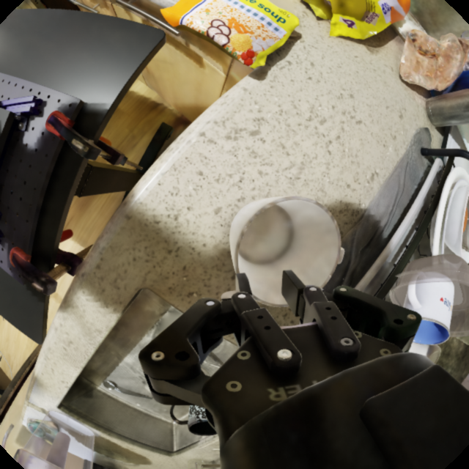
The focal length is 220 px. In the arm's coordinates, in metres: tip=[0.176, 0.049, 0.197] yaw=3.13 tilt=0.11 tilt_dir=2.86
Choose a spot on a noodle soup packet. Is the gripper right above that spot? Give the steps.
Noodle soup packet: at (264, 30)
Where the gripper would land: (237, 246)
Error right in the picture ~ 0.038 m
Error up in the picture ~ 0.293 m
Picture right, in the arm's axes = (cos(yaw), sin(yaw)) = (cos(3.13), sin(3.13)) = (-1.000, 0.012)
Picture up, in the arm's axes = (-sin(yaw), cos(yaw)) = (-0.012, -1.000)
Move = error right * picture right + error up * picture up = 0.038 * (-1.000, 0.012) + 0.293 * (-0.012, -1.000) = (-0.042, -0.293) m
New position = tip + move = (0.176, 0.049) + (-0.042, -0.293) = (0.134, -0.244) m
Distance to move = sqrt((-0.042)**2 + (-0.293)**2) = 0.296 m
Lined up (within 0.02 m)? 0.296 >= 0.02, so no
